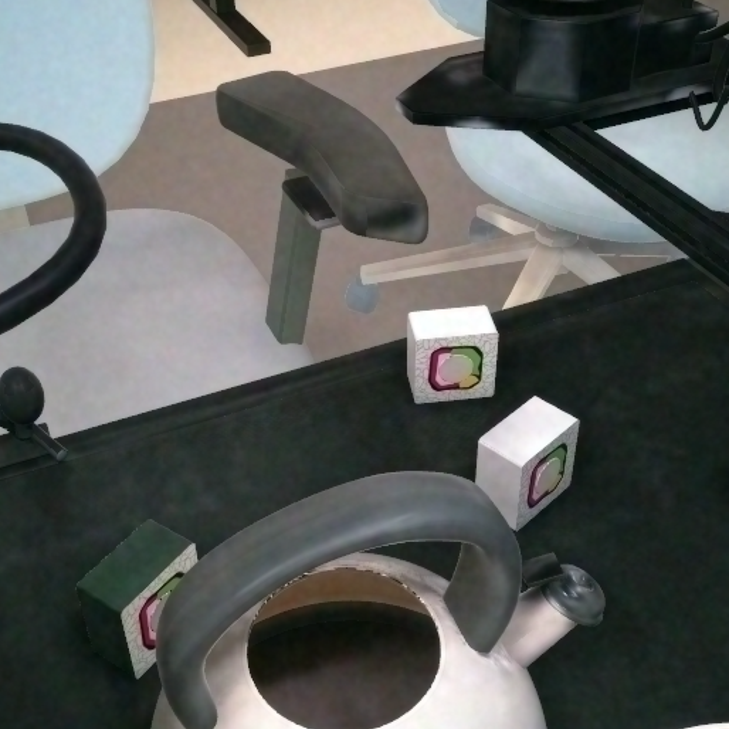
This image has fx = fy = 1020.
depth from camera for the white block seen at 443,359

45.4 cm

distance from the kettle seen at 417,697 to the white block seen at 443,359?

15.7 cm

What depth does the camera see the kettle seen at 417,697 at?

34.6 cm

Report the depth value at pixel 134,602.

33.6 cm

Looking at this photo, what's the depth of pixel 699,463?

43.6 cm

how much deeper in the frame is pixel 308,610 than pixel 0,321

24.6 cm

